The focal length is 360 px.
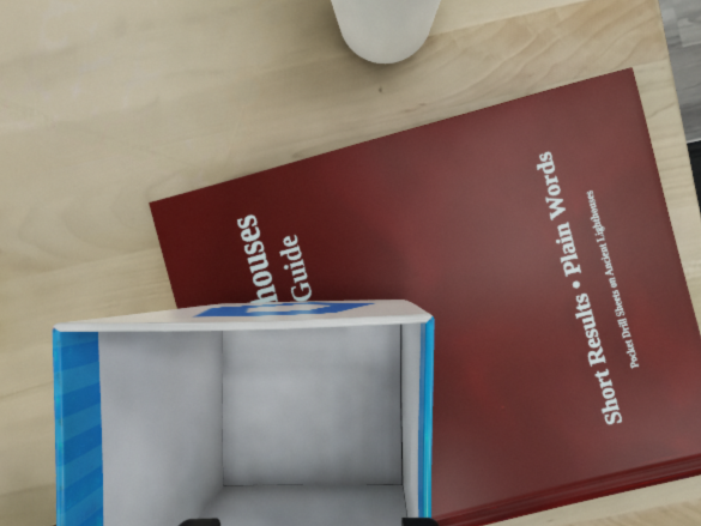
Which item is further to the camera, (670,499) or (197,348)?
(670,499)

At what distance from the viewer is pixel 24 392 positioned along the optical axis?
0.746ft

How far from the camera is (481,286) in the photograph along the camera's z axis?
170mm

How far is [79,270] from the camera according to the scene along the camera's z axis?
0.229 metres

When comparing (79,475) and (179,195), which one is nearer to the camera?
(79,475)

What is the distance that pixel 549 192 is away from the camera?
17.0cm

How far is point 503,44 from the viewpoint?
0.216 m

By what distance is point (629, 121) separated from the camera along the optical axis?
0.169 metres

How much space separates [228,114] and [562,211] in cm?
19.3

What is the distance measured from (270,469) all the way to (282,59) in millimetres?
226

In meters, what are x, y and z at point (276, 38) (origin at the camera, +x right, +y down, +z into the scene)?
(-0.041, -0.128, 0.228)

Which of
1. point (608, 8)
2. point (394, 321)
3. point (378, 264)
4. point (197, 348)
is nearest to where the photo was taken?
point (394, 321)

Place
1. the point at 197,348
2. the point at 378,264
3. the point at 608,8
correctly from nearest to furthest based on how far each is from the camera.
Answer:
1. the point at 197,348
2. the point at 378,264
3. the point at 608,8

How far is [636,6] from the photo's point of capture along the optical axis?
21.0 cm

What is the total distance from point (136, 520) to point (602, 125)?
24.3 centimetres

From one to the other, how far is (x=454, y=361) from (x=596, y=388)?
6.9 centimetres

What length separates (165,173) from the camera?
0.228 m

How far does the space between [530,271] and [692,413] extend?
0.103 meters

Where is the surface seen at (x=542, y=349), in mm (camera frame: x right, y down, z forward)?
(94, 43, 165)

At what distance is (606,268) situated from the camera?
0.542 feet

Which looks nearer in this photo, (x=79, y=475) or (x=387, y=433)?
(x=79, y=475)

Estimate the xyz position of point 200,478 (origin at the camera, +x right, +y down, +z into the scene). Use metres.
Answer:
(-0.063, 0.094, 0.151)

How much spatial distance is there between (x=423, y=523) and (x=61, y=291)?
25.3cm
